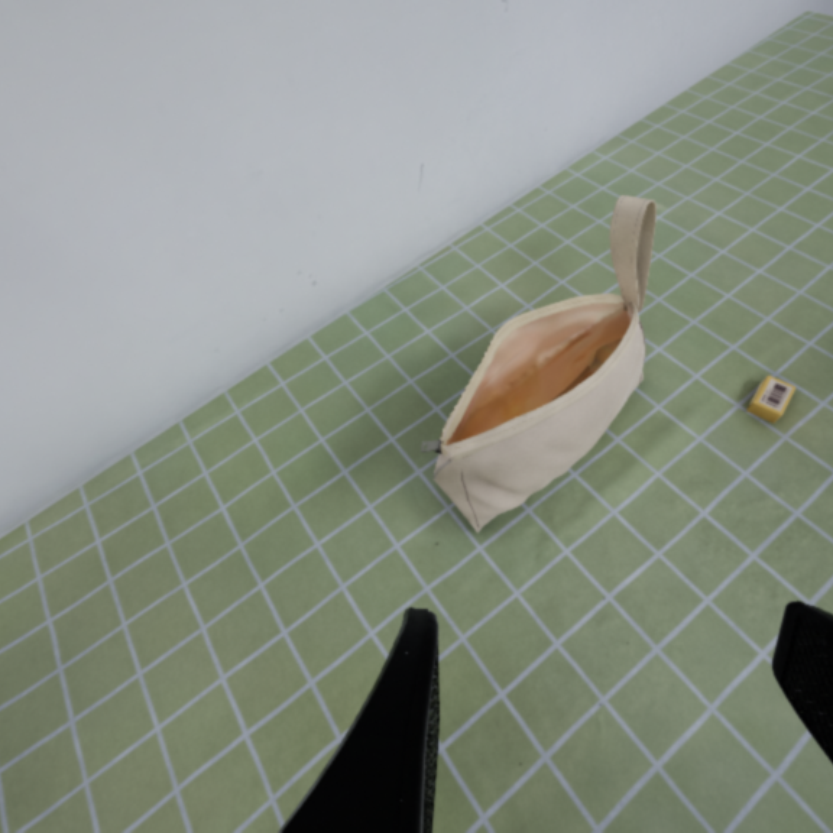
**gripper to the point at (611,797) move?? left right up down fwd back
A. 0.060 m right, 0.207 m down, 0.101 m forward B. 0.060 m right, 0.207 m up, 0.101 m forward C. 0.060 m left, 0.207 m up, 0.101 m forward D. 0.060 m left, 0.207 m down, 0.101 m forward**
A

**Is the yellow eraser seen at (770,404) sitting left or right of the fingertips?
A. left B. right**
B

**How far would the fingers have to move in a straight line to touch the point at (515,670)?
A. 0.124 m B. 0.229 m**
B

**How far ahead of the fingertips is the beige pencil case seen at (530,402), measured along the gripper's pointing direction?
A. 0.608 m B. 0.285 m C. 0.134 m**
B

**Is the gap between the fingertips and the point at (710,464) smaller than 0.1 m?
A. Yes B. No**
B

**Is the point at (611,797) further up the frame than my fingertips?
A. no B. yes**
A

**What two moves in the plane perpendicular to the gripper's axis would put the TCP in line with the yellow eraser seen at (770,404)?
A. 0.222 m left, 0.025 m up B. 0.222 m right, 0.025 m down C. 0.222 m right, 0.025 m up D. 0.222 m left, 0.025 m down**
B

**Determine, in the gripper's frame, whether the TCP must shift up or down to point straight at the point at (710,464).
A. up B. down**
B

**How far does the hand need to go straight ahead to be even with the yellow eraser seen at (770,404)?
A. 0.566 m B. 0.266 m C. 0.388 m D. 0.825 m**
B

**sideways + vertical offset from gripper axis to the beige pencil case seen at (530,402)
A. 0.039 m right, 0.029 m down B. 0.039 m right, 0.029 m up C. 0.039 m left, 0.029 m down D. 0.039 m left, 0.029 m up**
A

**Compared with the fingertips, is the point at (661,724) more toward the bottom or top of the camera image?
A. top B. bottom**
B

